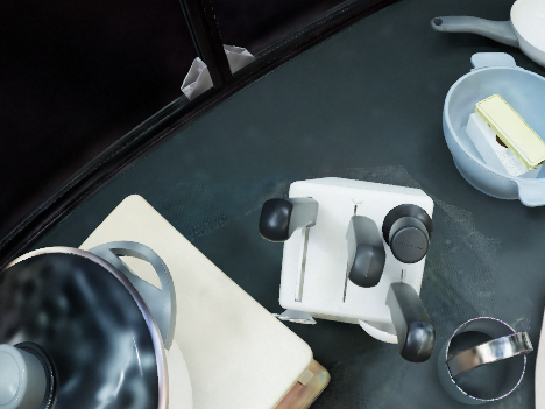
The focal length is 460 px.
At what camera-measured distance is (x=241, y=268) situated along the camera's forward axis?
14.10 inches

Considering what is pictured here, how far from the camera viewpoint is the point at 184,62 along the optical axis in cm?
41.1

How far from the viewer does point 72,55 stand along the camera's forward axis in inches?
13.17

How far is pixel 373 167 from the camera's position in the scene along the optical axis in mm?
381

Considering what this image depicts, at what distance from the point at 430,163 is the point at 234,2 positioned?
22.9cm

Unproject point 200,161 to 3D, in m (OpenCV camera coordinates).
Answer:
(-0.066, -0.039, 0.416)

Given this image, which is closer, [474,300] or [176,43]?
[474,300]

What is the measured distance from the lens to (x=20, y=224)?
1.315ft

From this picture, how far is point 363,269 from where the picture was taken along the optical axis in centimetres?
16.5

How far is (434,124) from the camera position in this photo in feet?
1.287

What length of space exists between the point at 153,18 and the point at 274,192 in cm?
18.1

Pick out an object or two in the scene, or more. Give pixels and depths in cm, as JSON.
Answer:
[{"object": "knife", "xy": [275, 230], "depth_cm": 17.2}, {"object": "pot lid", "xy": [52, 340], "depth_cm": 16.2}]

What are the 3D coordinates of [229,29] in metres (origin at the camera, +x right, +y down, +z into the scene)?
(-0.045, -0.164, 0.415)

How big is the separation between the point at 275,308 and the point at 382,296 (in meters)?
0.135

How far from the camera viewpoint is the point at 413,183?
1.204 ft

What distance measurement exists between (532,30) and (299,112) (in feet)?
0.932
